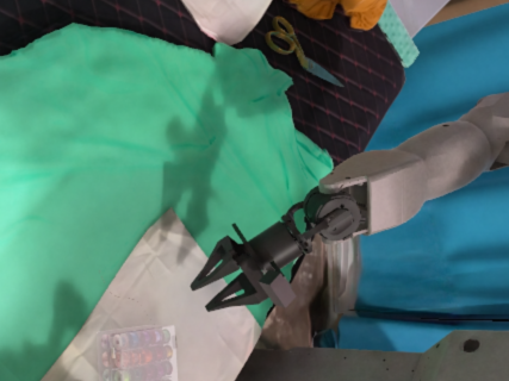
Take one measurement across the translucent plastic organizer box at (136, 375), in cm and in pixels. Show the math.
Real span: about 10.9 cm
Edge pixels: (99, 377), (177, 373)
Span in pixels = sqrt((177 - 99)^2 + (377 - 373)^2) = 78 px
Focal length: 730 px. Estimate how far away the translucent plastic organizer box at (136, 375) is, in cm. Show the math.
Depth = focal length * real span / span in pixels = 730 * 10.9 / 78 = 102.0 cm
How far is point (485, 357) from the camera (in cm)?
102.2
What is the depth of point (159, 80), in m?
1.110
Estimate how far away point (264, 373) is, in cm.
135.5
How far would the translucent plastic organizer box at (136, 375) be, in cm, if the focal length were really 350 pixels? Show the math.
Depth = focal length * real span / span in pixels = 350 * 10.9 / 78 = 48.9 cm
